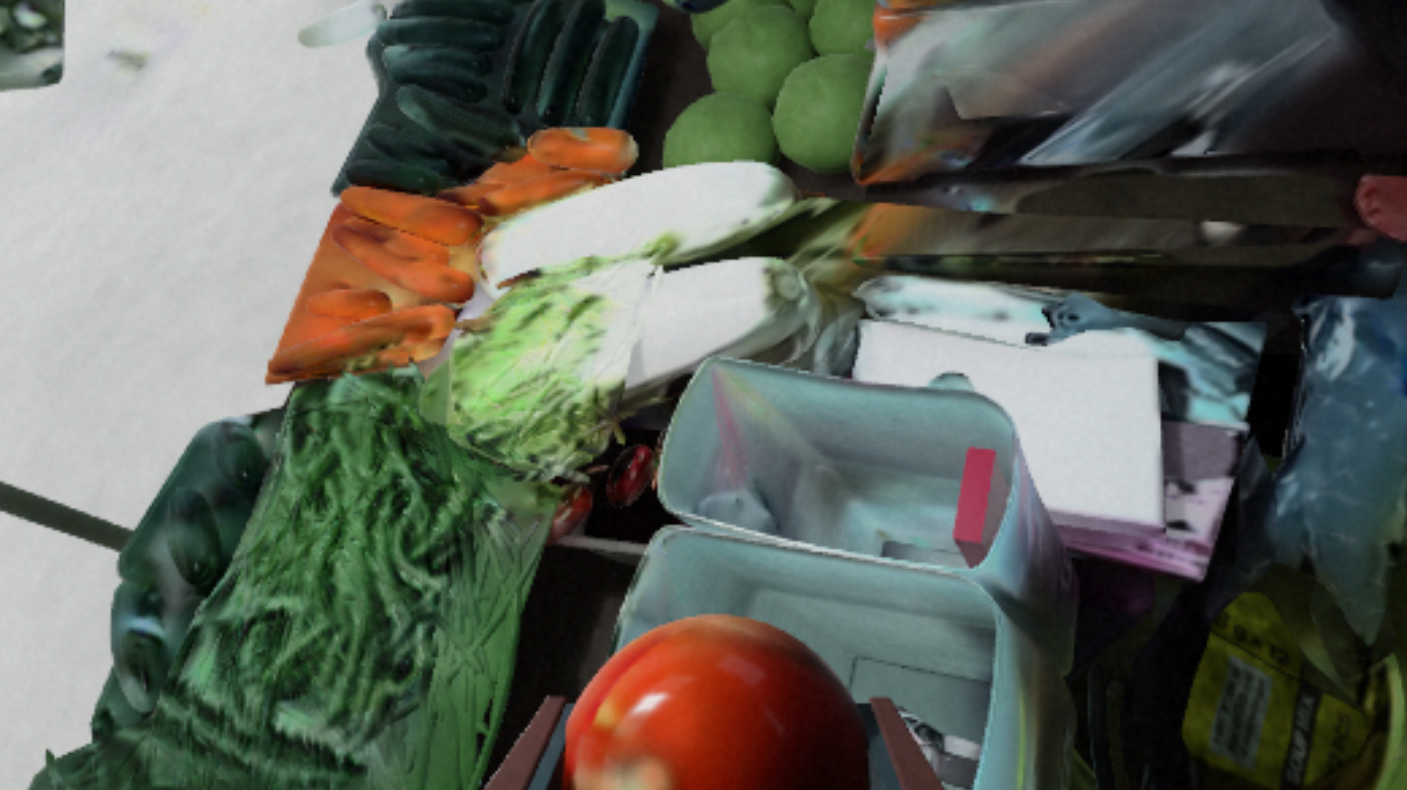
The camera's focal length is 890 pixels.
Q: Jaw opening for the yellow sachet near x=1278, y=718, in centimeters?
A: 9.8 centimeters
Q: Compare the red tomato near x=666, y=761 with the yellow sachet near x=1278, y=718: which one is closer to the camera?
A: The red tomato
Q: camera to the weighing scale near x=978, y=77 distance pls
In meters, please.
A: 0.516 meters
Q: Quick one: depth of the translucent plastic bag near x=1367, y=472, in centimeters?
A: 50.6 centimeters
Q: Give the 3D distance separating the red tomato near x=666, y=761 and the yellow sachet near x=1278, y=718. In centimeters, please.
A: 51.9 centimeters
